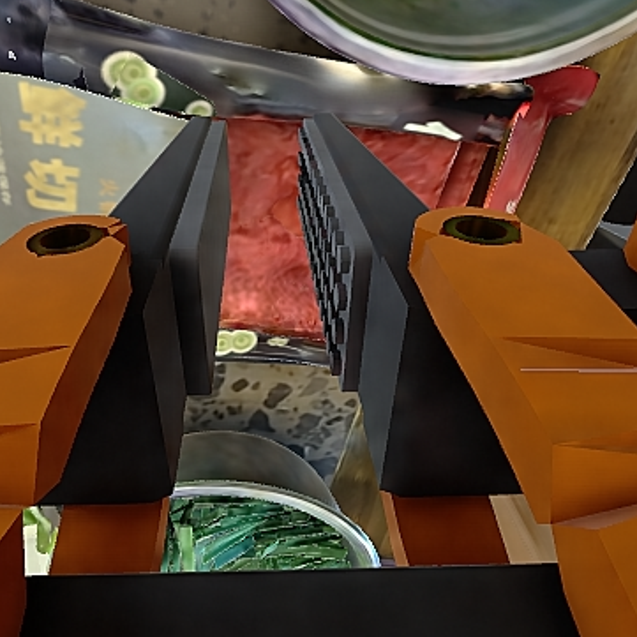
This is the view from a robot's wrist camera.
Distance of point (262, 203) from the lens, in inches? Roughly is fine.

9in.

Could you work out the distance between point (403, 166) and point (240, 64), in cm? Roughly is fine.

9cm.

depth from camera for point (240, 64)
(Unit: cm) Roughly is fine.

19cm.

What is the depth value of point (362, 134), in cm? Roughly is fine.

22cm.

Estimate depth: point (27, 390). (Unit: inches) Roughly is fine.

1in.

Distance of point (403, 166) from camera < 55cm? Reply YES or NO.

YES.

